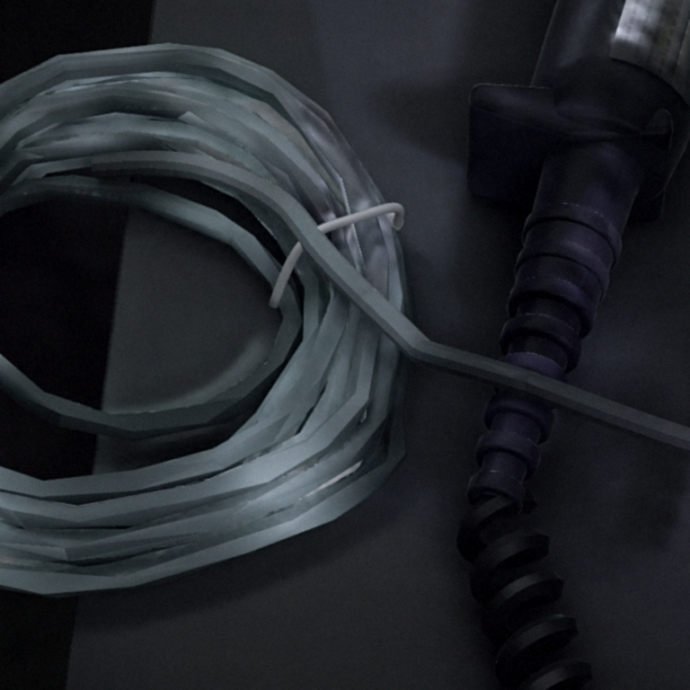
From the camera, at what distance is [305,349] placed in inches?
22.25

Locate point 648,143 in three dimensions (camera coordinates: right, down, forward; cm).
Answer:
(6.7, -4.4, 57.4)

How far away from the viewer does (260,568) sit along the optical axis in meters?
0.551

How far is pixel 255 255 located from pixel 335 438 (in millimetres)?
60

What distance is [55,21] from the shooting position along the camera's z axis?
63.48 inches

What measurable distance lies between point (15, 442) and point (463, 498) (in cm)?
90.1

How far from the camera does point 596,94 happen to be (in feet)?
1.882

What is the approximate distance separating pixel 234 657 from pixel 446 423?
73 millimetres

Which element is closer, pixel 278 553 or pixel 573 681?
pixel 573 681

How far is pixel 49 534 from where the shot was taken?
1.773ft

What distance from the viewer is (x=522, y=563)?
0.539m

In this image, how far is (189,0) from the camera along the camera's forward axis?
25.35 inches

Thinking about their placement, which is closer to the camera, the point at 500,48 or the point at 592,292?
the point at 592,292

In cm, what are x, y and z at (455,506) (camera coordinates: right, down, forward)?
(2.4, 3.5, 55.8)

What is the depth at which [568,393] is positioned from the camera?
534 mm

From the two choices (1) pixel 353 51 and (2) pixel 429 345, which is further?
(1) pixel 353 51

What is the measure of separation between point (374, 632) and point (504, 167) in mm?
116
